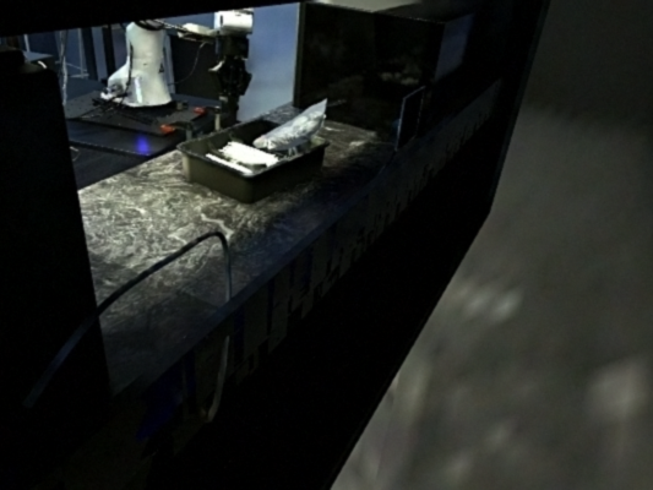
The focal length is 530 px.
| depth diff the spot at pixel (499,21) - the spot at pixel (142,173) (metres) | 0.71 |
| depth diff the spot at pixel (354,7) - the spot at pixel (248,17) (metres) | 0.36 |
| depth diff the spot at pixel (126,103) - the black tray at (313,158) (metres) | 0.38 |
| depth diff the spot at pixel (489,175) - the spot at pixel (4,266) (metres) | 2.35 |
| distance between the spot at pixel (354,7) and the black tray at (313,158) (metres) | 0.53 |
